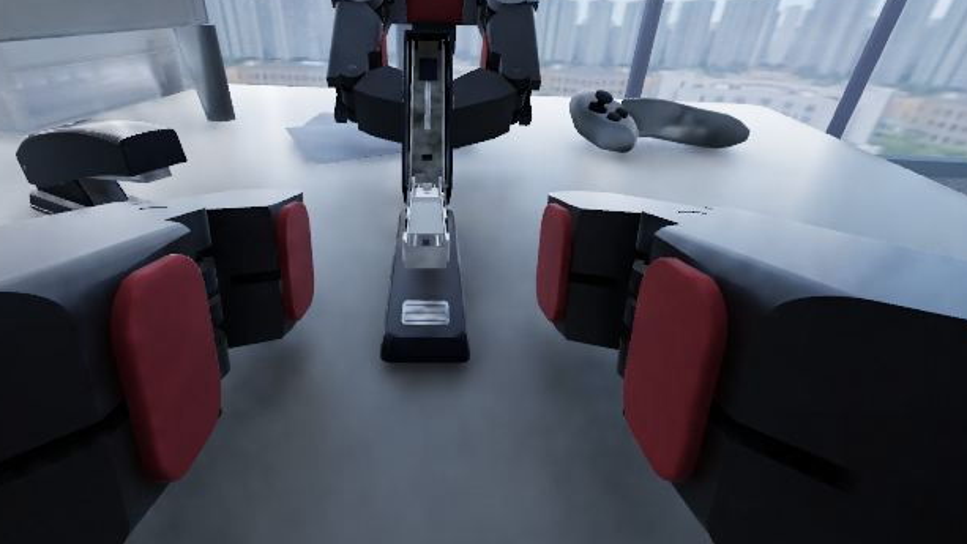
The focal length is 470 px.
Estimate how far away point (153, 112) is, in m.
0.500
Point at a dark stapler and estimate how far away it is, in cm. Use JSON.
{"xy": [417, 324], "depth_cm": 16.5}
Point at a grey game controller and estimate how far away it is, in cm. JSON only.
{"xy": [675, 123], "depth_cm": 39.5}
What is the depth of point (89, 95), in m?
0.465
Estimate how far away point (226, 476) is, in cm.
12.4
